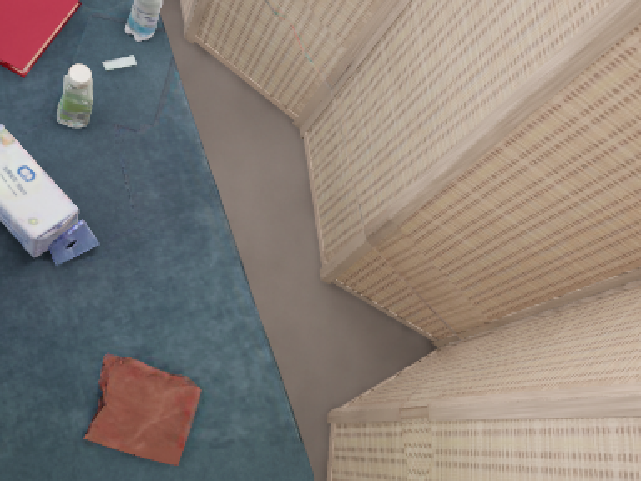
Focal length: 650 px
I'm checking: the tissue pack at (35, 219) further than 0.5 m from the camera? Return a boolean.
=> True
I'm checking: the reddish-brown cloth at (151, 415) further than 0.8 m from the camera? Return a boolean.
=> True
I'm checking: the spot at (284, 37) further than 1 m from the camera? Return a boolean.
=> True
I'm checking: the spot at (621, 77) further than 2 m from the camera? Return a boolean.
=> False
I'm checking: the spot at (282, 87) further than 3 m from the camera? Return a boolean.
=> False
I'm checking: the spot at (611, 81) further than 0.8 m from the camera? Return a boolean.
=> True
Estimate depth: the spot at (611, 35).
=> 1.0 m
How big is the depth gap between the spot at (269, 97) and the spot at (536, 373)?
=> 1.0 m
